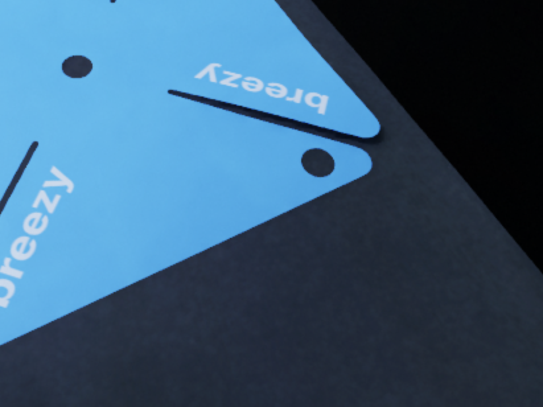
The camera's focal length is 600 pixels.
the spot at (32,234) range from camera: 22.1 centimetres
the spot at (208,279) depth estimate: 22.5 centimetres
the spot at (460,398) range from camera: 22.1 centimetres
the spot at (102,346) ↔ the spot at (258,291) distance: 6.0 centimetres
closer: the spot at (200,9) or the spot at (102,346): the spot at (102,346)
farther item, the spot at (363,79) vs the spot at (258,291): the spot at (363,79)
